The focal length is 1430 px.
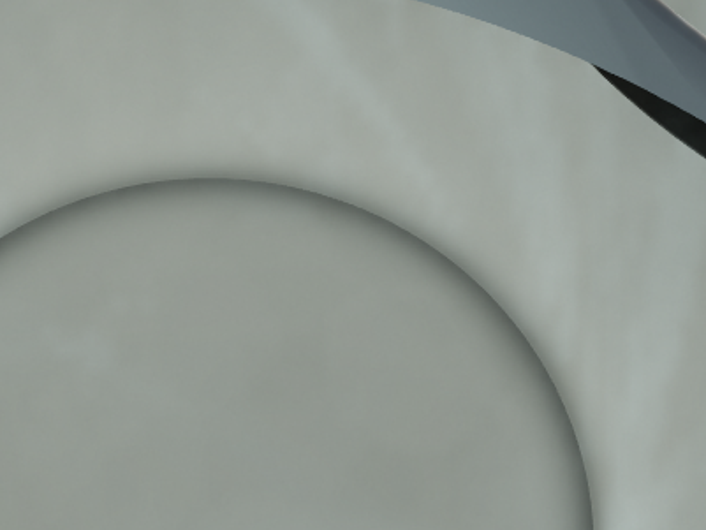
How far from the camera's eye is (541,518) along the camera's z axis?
4.78 inches

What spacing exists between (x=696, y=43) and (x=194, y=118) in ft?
0.362

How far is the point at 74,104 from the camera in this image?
4.74 inches

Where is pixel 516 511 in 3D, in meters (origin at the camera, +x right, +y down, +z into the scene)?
(0.014, 0.021, 0.122)

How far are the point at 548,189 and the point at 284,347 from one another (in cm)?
2.7

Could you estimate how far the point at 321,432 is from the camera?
0.403 feet

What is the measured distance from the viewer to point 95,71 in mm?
118

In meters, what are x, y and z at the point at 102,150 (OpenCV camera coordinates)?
(-0.022, -0.010, 0.127)

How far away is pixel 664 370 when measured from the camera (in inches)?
4.35

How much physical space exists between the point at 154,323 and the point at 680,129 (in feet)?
0.355

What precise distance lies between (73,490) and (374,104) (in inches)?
1.62

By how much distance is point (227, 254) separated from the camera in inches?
5.11

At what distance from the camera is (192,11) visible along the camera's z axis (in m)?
0.116

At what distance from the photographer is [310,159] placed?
13.0 cm

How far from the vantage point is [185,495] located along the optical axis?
11.9 centimetres

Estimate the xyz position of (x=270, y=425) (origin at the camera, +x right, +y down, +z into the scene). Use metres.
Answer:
(-0.007, 0.014, 0.123)

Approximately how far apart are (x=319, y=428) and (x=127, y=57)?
35 mm
